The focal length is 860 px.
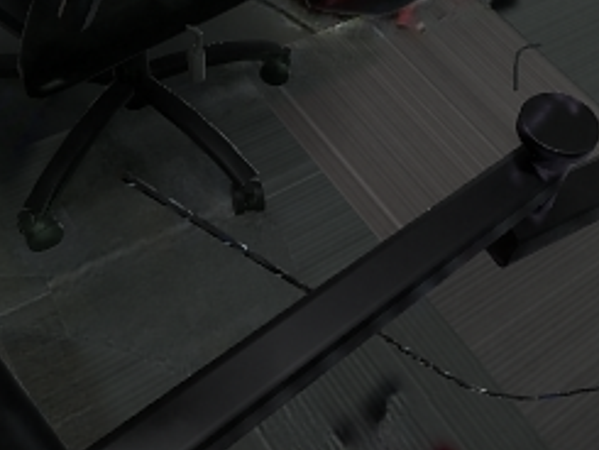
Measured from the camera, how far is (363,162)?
164.1 cm

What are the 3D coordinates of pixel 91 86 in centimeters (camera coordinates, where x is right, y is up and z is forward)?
(-40.1, 27.3, 171.2)

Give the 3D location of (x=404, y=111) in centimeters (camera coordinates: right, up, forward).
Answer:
(21.5, 23.2, 172.4)

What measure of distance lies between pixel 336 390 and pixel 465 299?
279 mm

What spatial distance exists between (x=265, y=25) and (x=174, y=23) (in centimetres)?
73.6

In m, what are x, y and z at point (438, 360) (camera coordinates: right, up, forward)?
(0.229, -0.219, 1.413)

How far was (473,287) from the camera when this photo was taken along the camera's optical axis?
58.82 inches

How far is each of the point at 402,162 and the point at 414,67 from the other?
27.0cm

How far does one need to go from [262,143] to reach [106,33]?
23.87 inches

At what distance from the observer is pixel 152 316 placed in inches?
56.54

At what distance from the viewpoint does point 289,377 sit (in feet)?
0.932

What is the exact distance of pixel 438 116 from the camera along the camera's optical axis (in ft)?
5.648

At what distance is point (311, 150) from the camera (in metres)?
1.651

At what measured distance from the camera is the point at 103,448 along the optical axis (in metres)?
0.265

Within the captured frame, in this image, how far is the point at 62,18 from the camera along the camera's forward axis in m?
1.057

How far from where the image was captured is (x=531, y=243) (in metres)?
0.371
